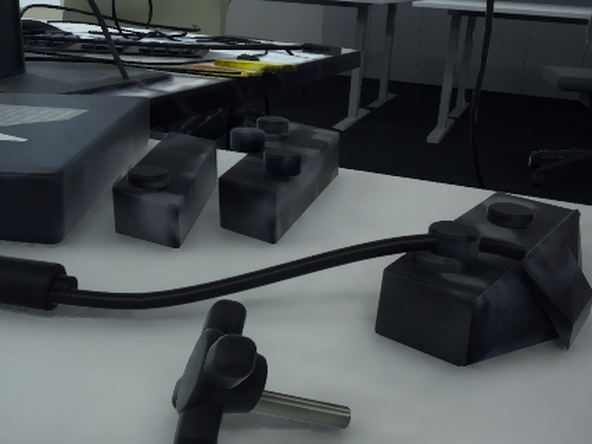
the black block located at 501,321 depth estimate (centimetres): 23.1
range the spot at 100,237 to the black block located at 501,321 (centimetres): 17.5
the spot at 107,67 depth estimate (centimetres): 74.6
